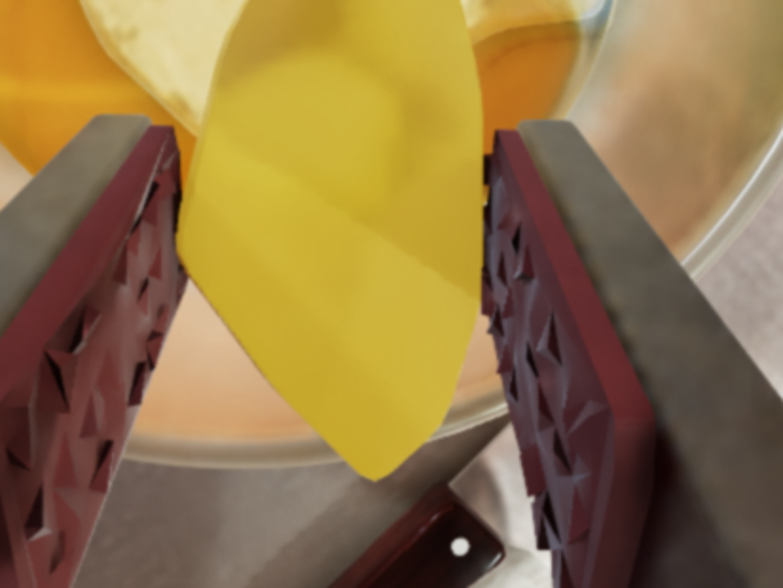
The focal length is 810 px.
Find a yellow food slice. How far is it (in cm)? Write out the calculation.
Pixel: (327, 116)
Endpoints: (197, 135), (483, 205)
Apparent size = sqrt((483 - 197)^2 + (205 - 135)^2) = 294 px
Real size: about 2.6 cm
Depth = focal length * real size / apparent size = 810 * 2.6 / 294 = 7.2 cm
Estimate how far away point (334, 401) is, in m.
0.080
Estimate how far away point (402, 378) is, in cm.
8.0
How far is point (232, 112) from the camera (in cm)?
6.7
